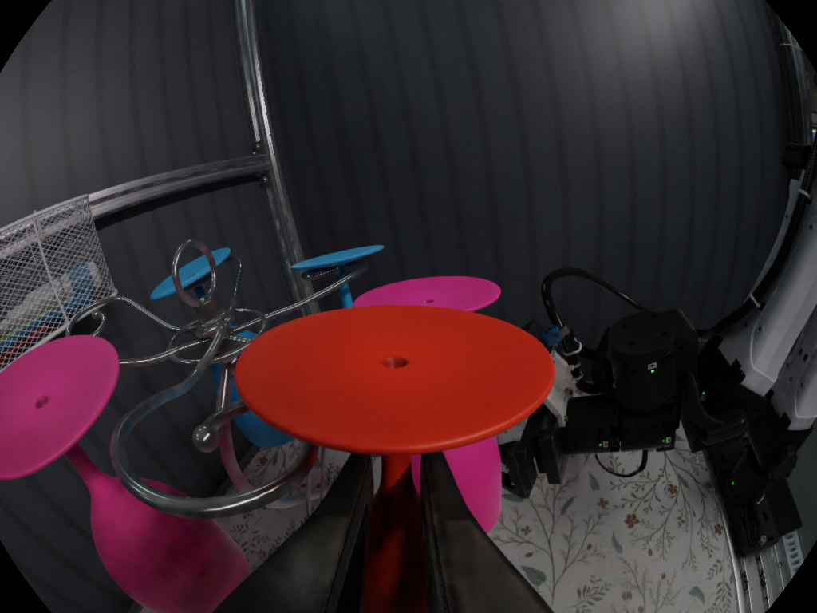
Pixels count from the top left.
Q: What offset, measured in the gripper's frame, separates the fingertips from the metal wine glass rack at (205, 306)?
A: The fingertips need to go 9.6 cm left, 2.0 cm up and 5.7 cm forward.
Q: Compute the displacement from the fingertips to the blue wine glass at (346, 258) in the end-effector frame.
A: It needs 4.0 cm left, 1.2 cm up and 14.2 cm forward.
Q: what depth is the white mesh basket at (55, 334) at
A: Somewhere near 14.8 cm.
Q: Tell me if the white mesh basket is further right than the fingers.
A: no
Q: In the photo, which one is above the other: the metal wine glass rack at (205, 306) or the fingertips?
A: The metal wine glass rack at (205, 306) appears above the fingertips in the photo.
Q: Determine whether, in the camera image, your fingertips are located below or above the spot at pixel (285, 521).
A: The fingertips appear above the spot at pixel (285, 521) in the camera image.
